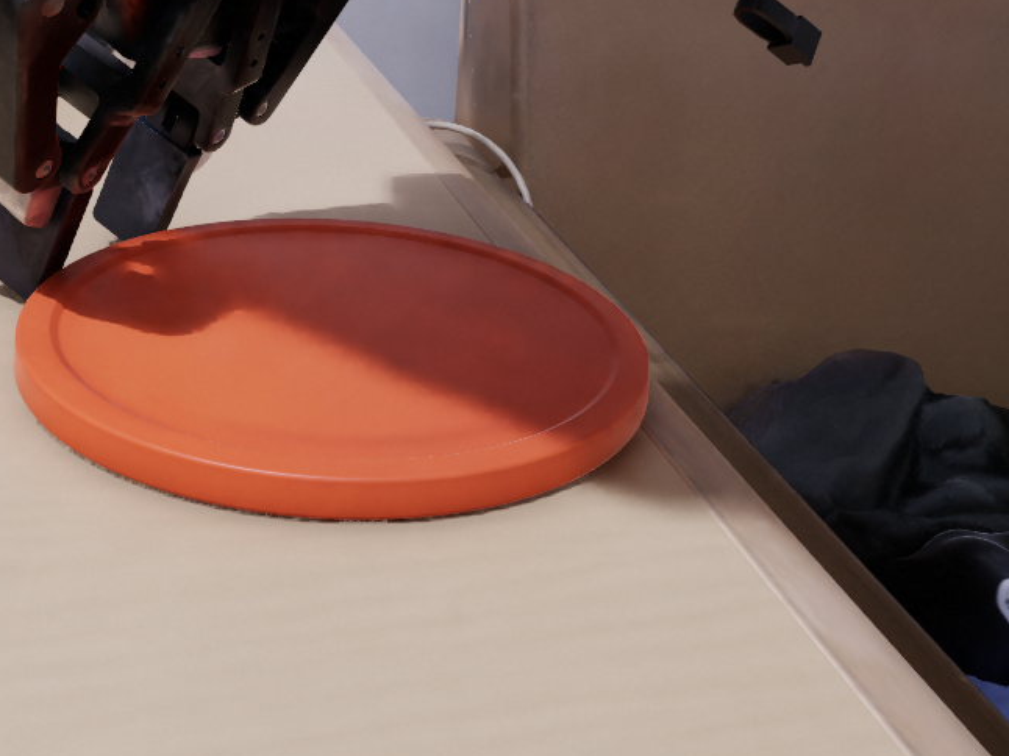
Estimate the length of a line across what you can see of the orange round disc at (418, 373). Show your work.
Real span ≈ 14.8 cm
Edge pixels: (14, 352), (649, 385)
Apparent span = √((649 − 14)² + (385 − 352)²) = 636 px
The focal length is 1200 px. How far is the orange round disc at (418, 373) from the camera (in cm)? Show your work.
Depth = focal length × real span ÷ apparent span = 1200 × 14.8 ÷ 636 = 27.9 cm
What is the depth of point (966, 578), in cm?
53.5
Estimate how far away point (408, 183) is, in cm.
45.5
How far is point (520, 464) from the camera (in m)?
0.249
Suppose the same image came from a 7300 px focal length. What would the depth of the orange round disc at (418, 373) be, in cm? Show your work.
Depth = focal length × real span ÷ apparent span = 7300 × 14.8 ÷ 636 = 169.9 cm
